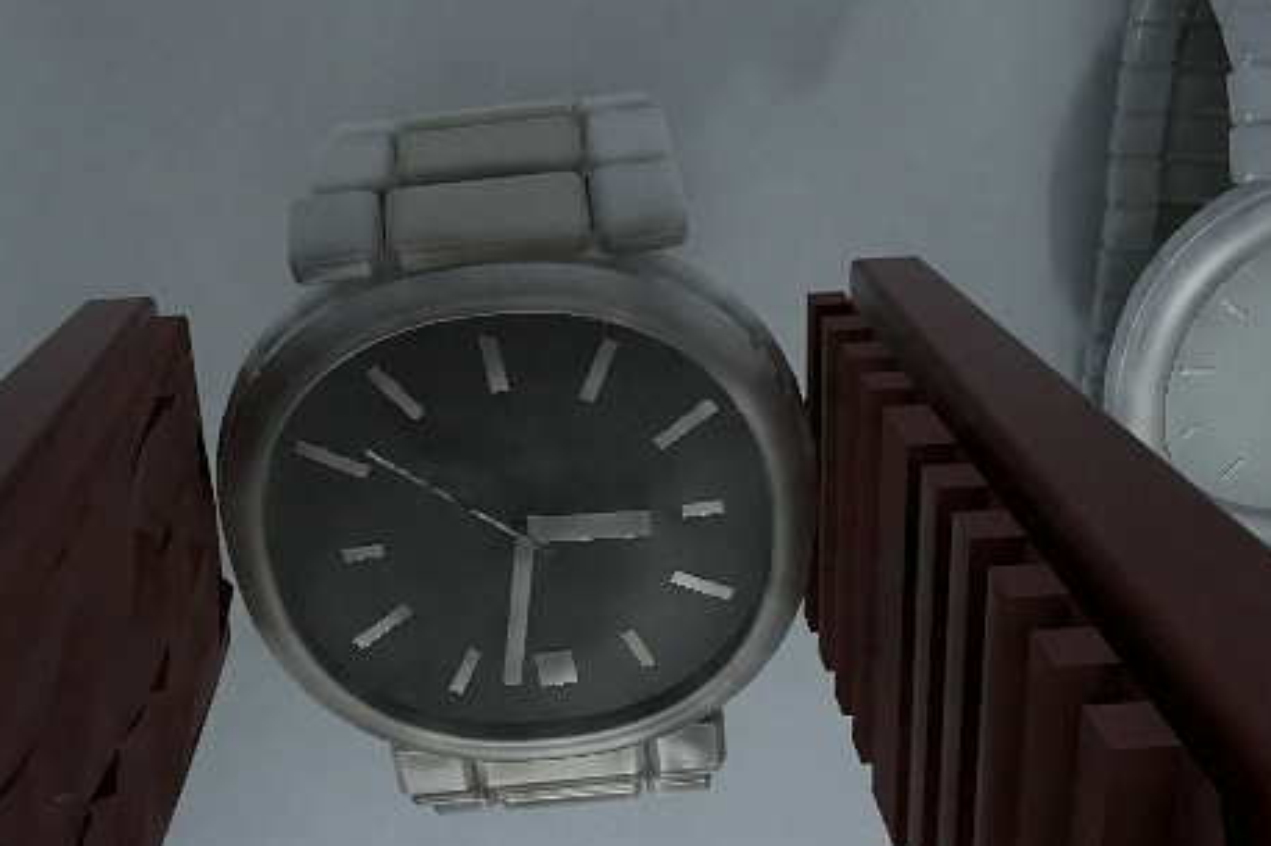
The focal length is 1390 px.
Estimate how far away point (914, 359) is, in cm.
6.6
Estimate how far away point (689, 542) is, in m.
0.078
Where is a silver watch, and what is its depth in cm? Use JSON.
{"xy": [570, 434], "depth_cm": 7.4}
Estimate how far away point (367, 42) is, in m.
0.129
